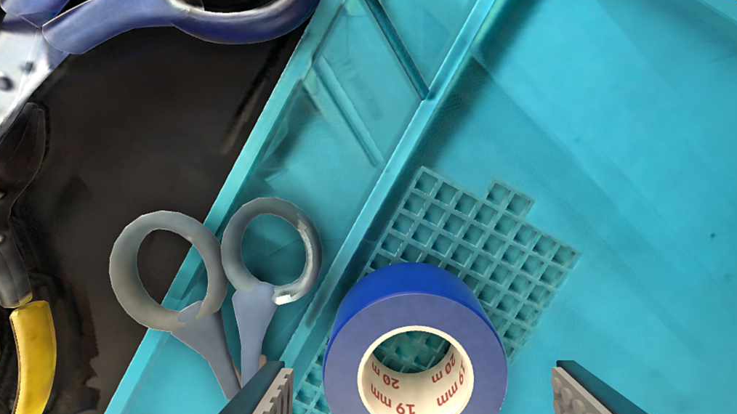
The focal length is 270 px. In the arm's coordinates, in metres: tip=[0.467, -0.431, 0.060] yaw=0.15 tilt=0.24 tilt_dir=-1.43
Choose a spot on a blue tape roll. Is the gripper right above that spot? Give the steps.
Blue tape roll: at (396, 406)
Where the gripper would land: (410, 331)
Error right in the image ≈ -0.006 m
Error up in the image ≈ -0.013 m
Image right, in the arm's axes = (cos(yaw), sin(yaw)) = (cos(0.15), sin(0.15)) = (0.989, 0.149)
Image up, in the arm's axes = (-sin(yaw), cos(yaw)) = (-0.149, 0.989)
Move = error right * image right + error up * image up = -0.006 * (0.989, 0.149) + (-0.013) * (-0.149, 0.989) = (-0.004, -0.014) m
Goal = tip + move = (0.467, -0.431) + (-0.004, -0.014) = (0.463, -0.445) m
Distance to move = sqrt((-0.004)^2 + (-0.014)^2) = 0.015 m
Lined up (within 0.02 m)? 0.015 < 0.02, so yes
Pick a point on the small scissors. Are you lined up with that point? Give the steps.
Small scissors: at (256, 303)
Where the gripper would land: (410, 331)
Error right in the image ≈ -0.050 m
Error up in the image ≈ 0.019 m
Image right, in the arm's axes = (cos(yaw), sin(yaw)) = (cos(0.15), sin(0.15)) = (0.989, 0.149)
Image up, in the arm's axes = (-sin(yaw), cos(yaw)) = (-0.149, 0.989)
Move = error right * image right + error up * image up = -0.050 * (0.989, 0.149) + 0.019 * (-0.149, 0.989) = (-0.052, 0.011) m
Goal = tip + move = (0.467, -0.431) + (-0.052, 0.011) = (0.415, -0.420) m
Distance to move = sqrt((-0.052)^2 + 0.011^2) = 0.053 m
Lined up (within 0.02 m)? 0.053 >= 0.02, so no
